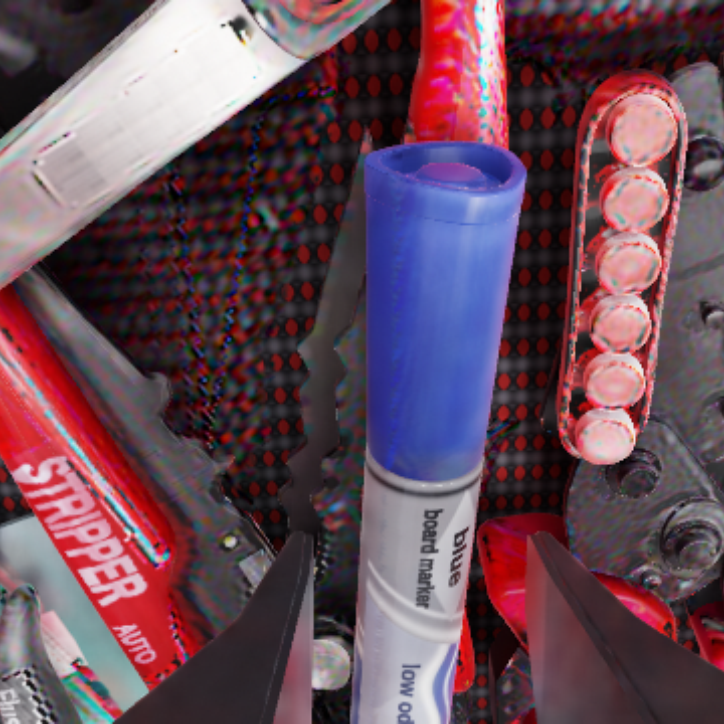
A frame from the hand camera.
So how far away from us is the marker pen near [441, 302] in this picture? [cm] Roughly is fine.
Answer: 12 centimetres
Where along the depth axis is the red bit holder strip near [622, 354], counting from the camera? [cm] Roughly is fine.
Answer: 13 centimetres
